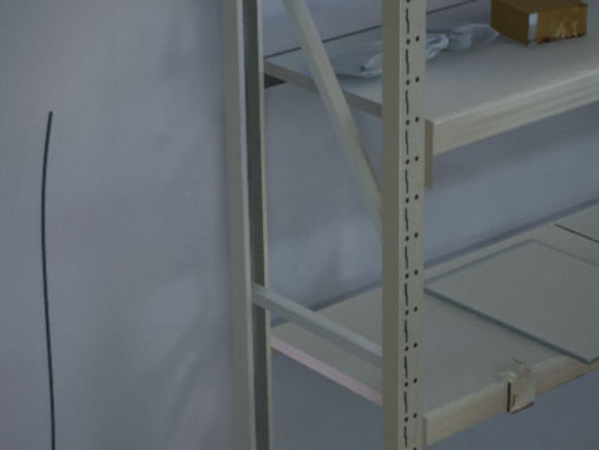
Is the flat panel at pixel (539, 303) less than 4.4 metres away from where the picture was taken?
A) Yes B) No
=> A
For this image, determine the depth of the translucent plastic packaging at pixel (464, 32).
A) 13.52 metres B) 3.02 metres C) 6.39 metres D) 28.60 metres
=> B
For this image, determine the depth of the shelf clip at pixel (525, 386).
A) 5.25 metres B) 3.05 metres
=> B
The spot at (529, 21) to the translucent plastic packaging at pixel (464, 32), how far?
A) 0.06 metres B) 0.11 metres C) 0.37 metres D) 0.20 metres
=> B
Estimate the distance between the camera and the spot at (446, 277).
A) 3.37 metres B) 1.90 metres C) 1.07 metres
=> A
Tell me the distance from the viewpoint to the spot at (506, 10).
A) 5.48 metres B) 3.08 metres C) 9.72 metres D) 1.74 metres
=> B
